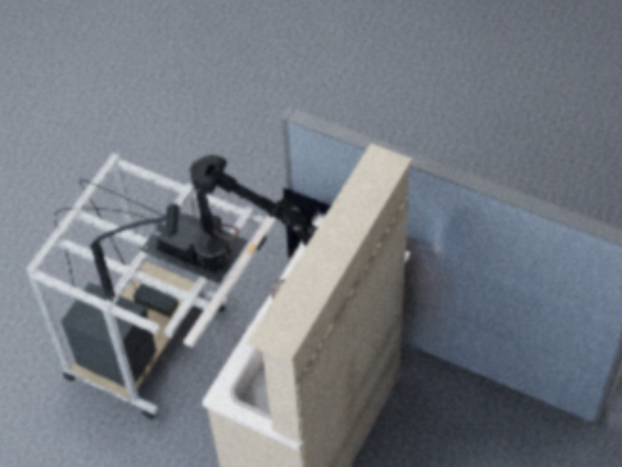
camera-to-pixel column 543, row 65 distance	484cm.
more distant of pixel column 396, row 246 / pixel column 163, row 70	Pixel column 163, row 70.
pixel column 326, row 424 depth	344cm.
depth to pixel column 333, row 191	371cm.
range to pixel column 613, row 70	481cm.
